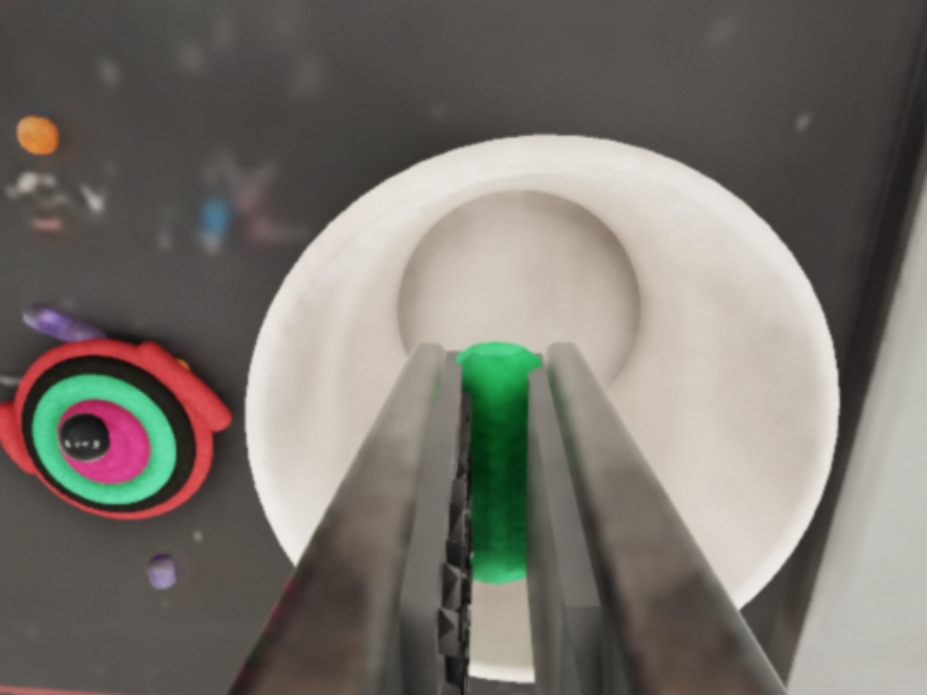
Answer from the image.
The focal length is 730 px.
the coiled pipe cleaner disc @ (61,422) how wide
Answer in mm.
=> around 42 mm
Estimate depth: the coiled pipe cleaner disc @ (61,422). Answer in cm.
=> around 15.1 cm
